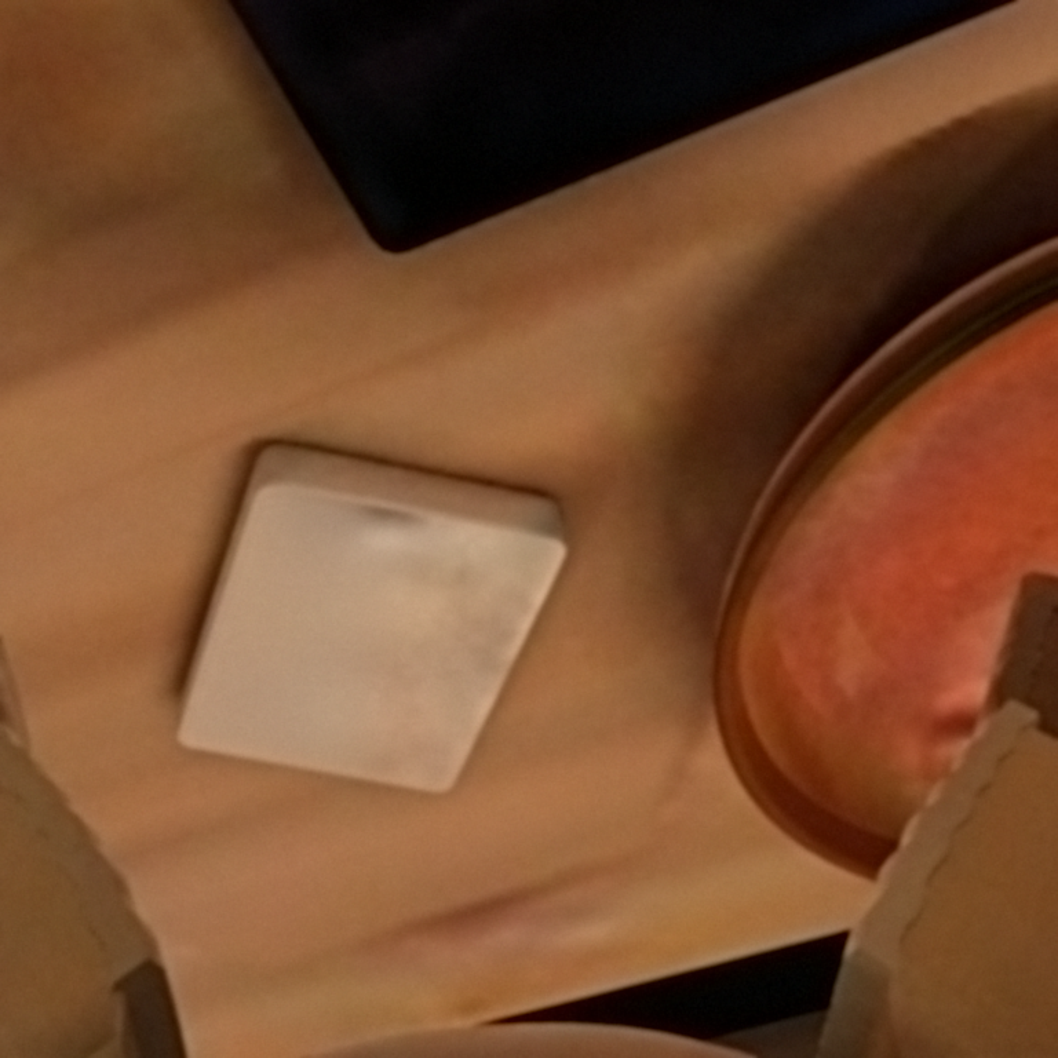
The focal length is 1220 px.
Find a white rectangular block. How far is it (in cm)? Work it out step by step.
Pixel: (383, 613)
Endpoints: (215, 591), (517, 652)
Span in pixels = √((517 − 215)² + (652 − 591)²) = 308 px
True span ≈ 7.5 cm
Distance = focal length × true span ÷ span in pixels = 1220 × 7.5 ÷ 308 = 29.7 cm
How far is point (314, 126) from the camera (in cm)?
20.8
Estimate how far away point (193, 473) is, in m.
0.285
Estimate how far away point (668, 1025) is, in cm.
98.9
